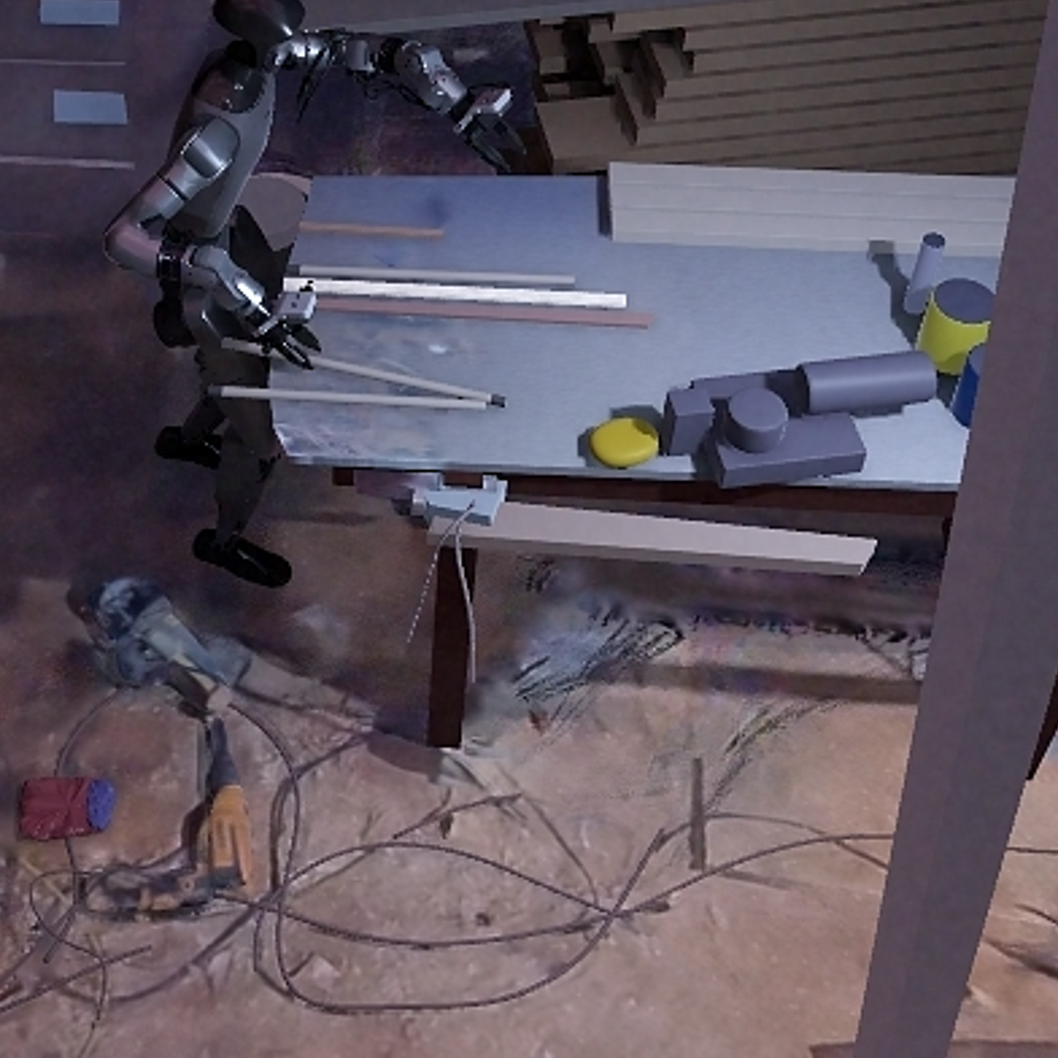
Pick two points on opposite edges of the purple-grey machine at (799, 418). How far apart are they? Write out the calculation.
Real size ≈ 16.6 cm
Edges: (793, 367), (806, 477)
Size in the image = √((806 - 793)² + (477 - 367)²) = 111 px
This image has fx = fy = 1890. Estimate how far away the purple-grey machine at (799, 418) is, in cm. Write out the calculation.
Distance from the camera = focal length × real size / size in the image = 1890 × 16.6 / 111 = 282.6 cm
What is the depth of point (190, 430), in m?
3.799
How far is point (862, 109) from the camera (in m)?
3.916
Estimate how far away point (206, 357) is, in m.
3.249
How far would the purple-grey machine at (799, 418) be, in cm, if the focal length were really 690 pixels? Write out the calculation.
Distance from the camera = focal length × real size / size in the image = 690 × 16.6 / 111 = 103.2 cm
